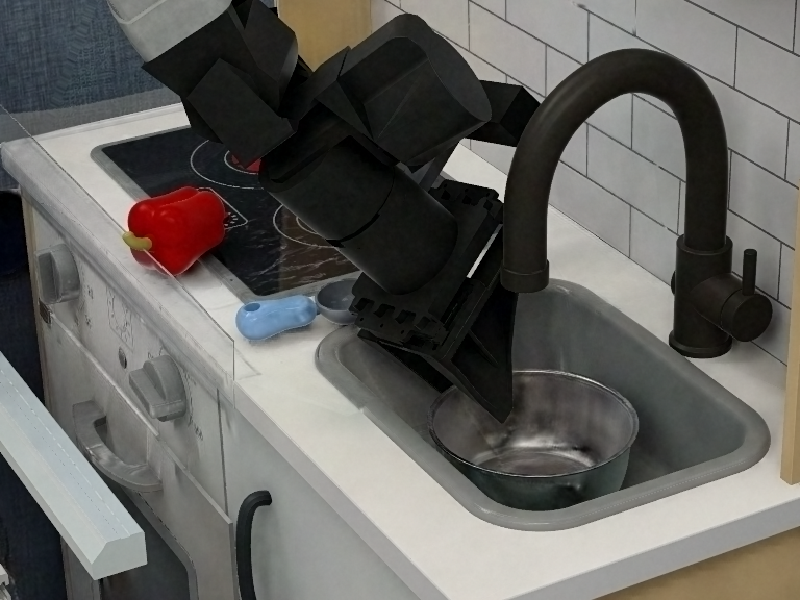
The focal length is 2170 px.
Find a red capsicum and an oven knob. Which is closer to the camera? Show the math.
Red capsicum: at (184, 211), depth ≈ 133.4 cm
Oven knob: at (57, 288), depth ≈ 148.8 cm
Compare the depths: 133.4 < 148.8
Answer: red capsicum
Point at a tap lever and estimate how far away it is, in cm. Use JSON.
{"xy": [744, 305], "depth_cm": 119.8}
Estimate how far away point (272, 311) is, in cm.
126.8
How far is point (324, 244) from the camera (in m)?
1.379
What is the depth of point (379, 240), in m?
1.175
